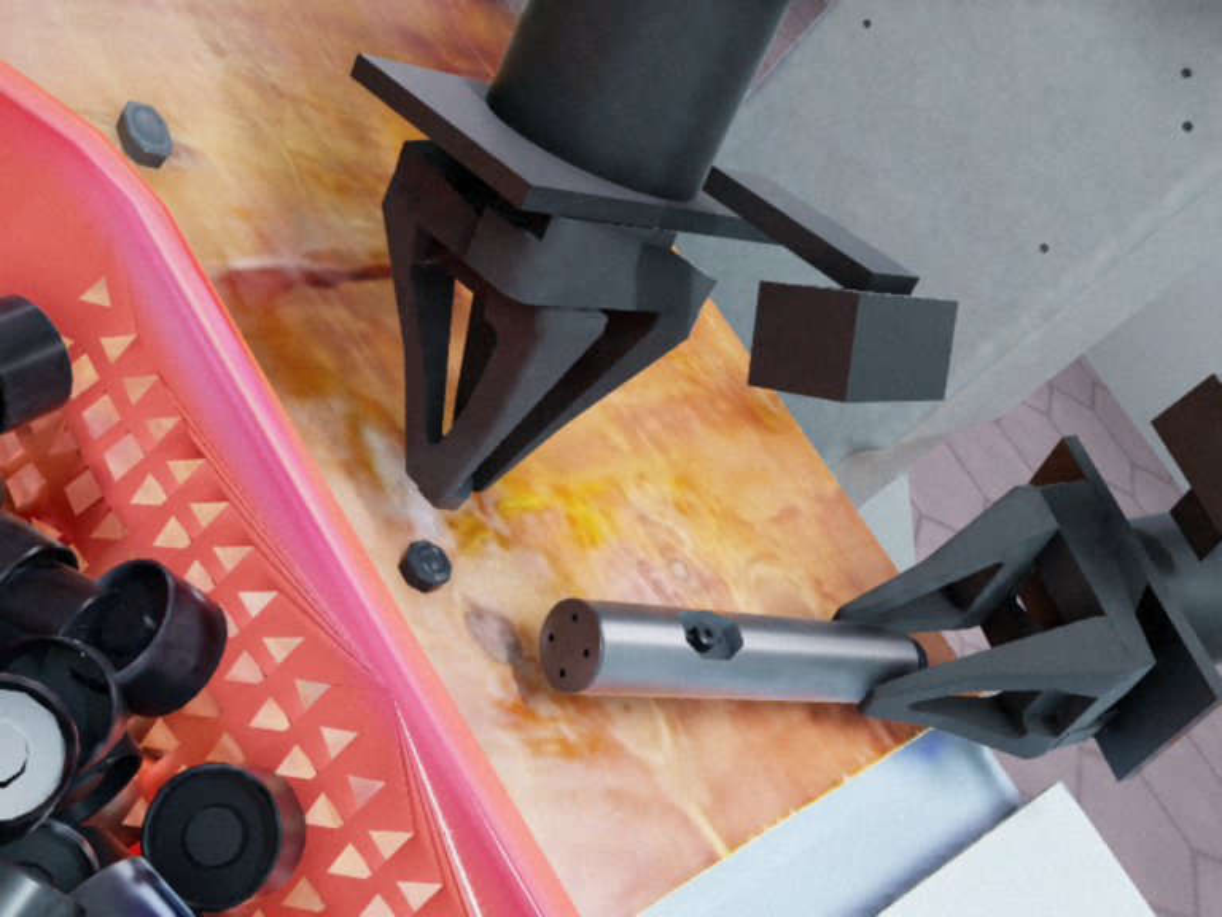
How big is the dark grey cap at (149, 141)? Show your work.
Real span ≈ 2.0 cm
Endpoints: (122, 110), (165, 159)
Span in the image = √((165 − 122)² + (159 − 110)²) = 65 px
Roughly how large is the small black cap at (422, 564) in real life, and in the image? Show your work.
Real span ≈ 1.5 cm
Endpoints: (405, 547), (443, 585)
Span in the image = √((443 − 405)² + (585 − 547)²) = 54 px
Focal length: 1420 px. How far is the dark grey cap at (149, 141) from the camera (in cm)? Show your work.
Depth = focal length × real span ÷ span in the image = 1420 × 2.0 ÷ 65 = 43.7 cm
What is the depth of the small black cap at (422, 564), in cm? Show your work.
Depth = focal length × real span ÷ span in the image = 1420 × 1.5 ÷ 54 = 39.4 cm
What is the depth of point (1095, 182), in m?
0.608
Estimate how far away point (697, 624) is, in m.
0.403
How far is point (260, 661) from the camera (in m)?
0.266
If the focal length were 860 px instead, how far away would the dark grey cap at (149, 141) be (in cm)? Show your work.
Depth = focal length × real span ÷ span in the image = 860 × 2.0 ÷ 65 = 26.5 cm
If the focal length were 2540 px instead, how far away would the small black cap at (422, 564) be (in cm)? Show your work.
Depth = focal length × real span ÷ span in the image = 2540 × 1.5 ÷ 54 = 70.6 cm
